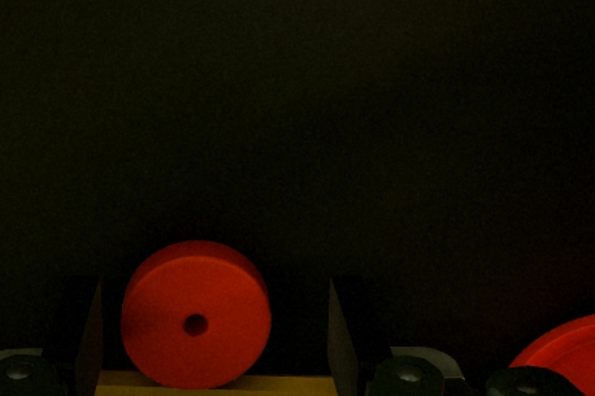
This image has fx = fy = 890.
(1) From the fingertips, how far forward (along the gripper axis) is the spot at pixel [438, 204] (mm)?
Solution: Roughly 12 mm.
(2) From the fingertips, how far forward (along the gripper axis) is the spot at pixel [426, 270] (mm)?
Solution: Roughly 12 mm.
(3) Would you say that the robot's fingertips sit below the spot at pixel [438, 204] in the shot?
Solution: Yes.
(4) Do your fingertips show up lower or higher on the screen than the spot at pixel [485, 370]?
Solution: Higher.
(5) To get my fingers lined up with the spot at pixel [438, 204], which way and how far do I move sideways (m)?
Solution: Right 0.052 m.
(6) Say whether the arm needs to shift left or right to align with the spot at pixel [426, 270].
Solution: Right.
